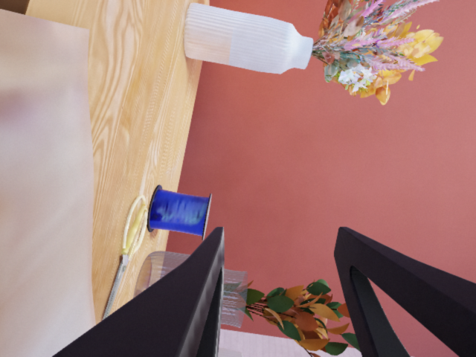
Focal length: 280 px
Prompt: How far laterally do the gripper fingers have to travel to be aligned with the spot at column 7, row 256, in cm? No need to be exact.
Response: 14 cm to the left.

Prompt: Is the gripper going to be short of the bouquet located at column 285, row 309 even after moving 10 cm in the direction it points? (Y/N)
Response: Y.

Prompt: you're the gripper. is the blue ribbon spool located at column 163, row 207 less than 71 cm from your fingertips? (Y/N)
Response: Y.

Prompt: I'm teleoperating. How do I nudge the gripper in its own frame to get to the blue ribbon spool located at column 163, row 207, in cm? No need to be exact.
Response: 14 cm to the left, 19 cm down, 32 cm forward.

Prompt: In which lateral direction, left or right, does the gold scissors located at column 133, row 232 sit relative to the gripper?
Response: Left.

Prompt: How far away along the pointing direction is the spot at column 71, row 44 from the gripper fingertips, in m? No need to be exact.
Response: Around 0.11 m.

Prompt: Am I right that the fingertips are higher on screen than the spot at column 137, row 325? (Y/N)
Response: Y.

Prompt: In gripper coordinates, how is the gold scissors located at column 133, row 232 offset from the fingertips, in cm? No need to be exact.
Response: 16 cm to the left, 17 cm down, 22 cm forward.

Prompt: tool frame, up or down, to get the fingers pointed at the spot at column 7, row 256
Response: Down.

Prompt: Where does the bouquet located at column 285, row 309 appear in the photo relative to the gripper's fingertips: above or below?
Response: Below.

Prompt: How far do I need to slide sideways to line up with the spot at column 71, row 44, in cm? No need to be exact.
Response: 12 cm to the left.

